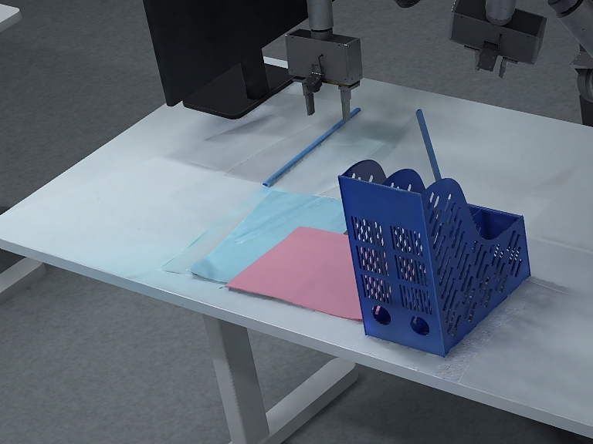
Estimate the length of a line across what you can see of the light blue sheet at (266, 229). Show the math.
True size: about 27.4 cm
Opposite edges: (208, 254), (338, 199)
Size in the image = sqrt((338 - 208)^2 + (254 - 199)^2) = 141 px
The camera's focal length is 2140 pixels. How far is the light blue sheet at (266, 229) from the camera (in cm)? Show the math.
Depth = focal length * true size / size in the image = 2140 * 27.4 / 141 = 415.9 cm
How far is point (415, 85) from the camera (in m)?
6.018
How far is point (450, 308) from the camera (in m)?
3.620
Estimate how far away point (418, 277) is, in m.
3.537
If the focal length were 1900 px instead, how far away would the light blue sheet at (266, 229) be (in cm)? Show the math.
Depth = focal length * true size / size in the image = 1900 * 27.4 / 141 = 369.2 cm
